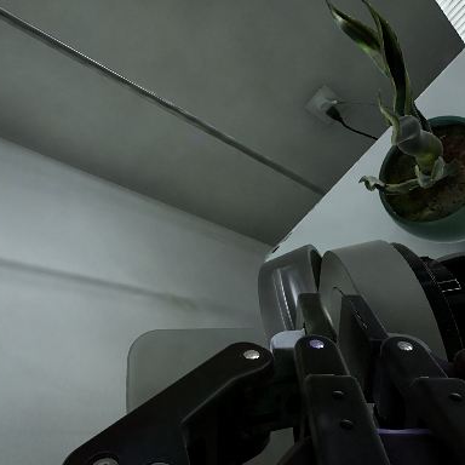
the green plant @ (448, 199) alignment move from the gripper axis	7.5 inches to the right and 0.8 inches down
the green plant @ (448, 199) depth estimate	19.3 inches
